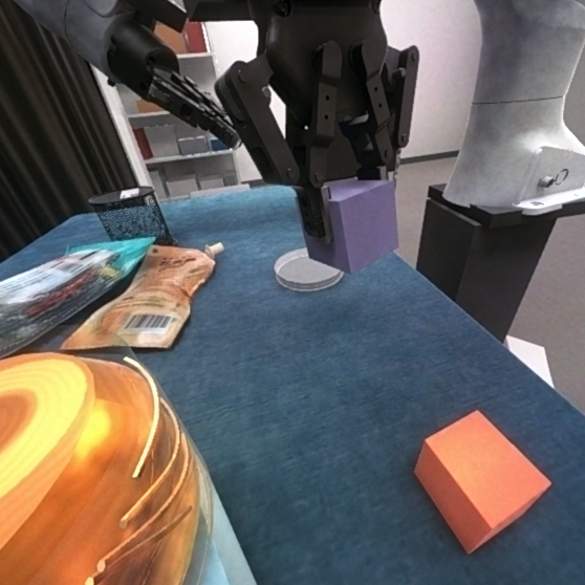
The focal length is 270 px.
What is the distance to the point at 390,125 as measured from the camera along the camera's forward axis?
3.539ft

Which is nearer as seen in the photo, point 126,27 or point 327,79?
point 327,79

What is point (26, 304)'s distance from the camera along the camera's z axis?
280 millimetres

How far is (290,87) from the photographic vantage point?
0.440 ft

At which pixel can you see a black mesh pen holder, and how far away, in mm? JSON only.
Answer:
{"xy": [133, 196], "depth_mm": 373}

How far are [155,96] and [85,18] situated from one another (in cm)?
11.5

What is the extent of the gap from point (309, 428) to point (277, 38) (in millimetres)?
217

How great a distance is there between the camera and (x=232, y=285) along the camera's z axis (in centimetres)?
33.0

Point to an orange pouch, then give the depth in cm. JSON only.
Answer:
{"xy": [161, 320], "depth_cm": 27.1}

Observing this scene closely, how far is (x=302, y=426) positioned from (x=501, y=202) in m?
0.427

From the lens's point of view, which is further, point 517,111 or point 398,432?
point 517,111

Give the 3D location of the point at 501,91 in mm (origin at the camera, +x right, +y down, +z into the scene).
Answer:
(276, -265, 330)

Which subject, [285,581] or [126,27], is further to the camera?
[126,27]

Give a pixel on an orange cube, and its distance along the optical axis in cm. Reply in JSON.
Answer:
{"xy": [451, 463], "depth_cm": 12.4}

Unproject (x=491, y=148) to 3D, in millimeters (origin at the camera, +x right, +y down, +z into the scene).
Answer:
(286, -208, 365)

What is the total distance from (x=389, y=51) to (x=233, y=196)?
0.545 meters

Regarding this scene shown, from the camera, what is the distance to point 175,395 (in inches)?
8.41

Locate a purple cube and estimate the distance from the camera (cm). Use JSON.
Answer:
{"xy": [361, 234], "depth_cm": 17.4}

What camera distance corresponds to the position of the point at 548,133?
340mm

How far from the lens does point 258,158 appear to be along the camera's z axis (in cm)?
15.3

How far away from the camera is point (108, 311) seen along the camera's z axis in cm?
29.0
